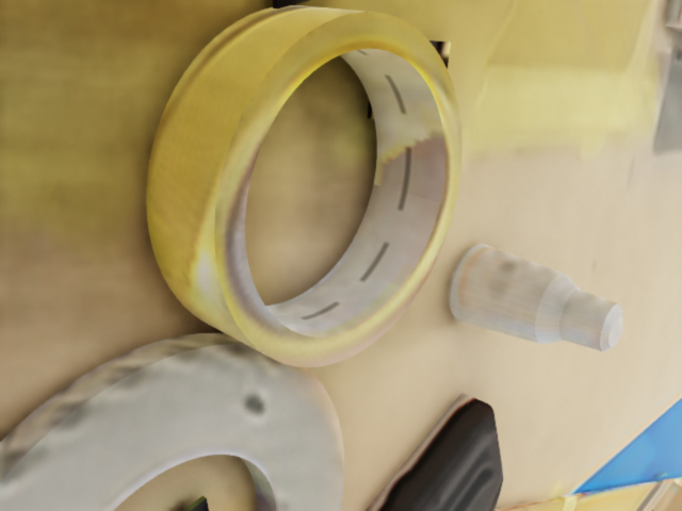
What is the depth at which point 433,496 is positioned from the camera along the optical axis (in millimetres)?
284

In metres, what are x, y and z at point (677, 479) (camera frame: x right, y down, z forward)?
(0.326, 0.218, 0.725)

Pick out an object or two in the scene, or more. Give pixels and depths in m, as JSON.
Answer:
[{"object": "yellow tape roll", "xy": [224, 154], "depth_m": 0.153}, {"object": "small white bottle", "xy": [478, 291], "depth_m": 0.278}]

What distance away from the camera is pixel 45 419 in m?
0.161

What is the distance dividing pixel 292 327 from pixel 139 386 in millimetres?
42

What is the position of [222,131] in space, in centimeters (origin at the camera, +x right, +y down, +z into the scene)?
(-2.5, -2.6, 15.5)

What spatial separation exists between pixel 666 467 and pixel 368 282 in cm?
60.3

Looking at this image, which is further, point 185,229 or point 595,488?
point 595,488

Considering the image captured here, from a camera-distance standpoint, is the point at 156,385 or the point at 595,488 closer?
the point at 156,385

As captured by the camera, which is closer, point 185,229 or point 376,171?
point 185,229

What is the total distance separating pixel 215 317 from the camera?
0.578 feet

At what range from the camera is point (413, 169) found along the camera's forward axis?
8.66 inches

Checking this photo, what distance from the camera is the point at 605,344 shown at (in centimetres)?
25.8

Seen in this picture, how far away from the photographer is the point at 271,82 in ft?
0.514

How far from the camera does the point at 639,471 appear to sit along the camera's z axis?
63.2 centimetres

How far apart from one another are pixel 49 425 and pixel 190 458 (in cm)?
4.3

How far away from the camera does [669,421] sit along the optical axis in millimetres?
667

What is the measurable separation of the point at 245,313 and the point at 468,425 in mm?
162
